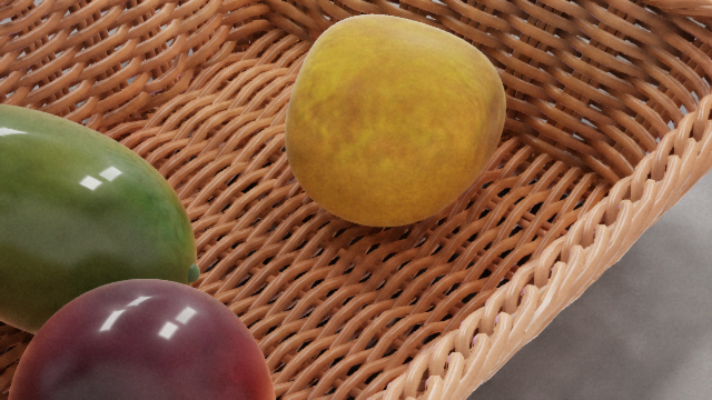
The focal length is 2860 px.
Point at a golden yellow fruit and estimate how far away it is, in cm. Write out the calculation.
Position in the image: (423, 138)
Edge pixels: (292, 91), (491, 157)
Span in pixels = √((491 - 292)² + (157 - 91)²) = 210 px
Real span ≈ 5.6 cm
Distance from the camera = focal length · real span / span in pixels = 2860 · 5.6 / 210 = 76.3 cm
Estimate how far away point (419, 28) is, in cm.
77.8
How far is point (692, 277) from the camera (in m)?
0.787
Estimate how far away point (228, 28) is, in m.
0.842
